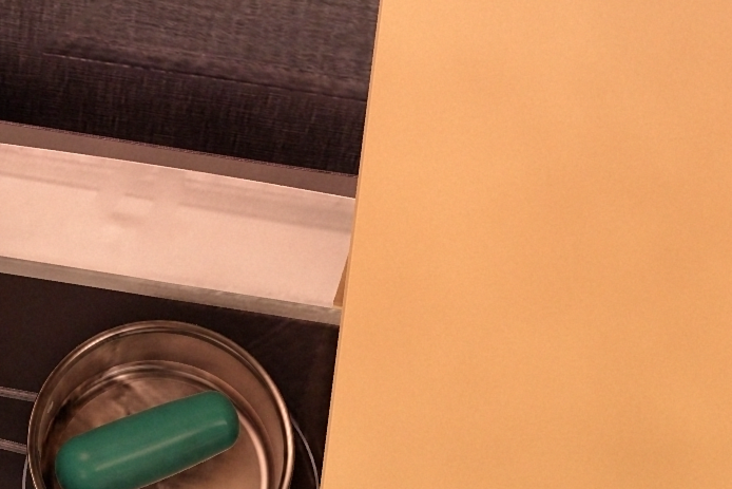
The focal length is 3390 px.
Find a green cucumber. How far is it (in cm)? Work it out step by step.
Pixel: (102, 458)
Opposite edges: (57, 480), (237, 413)
Size in pixels = √((237 - 57)² + (480 - 413)²) = 192 px
Actual size ≈ 6.9 cm
Distance from the camera = focal length × actual size / size in pixels = 3390 × 6.9 / 192 = 121.8 cm
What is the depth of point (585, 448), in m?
0.789
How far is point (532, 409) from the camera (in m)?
0.792
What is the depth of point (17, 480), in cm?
123.1
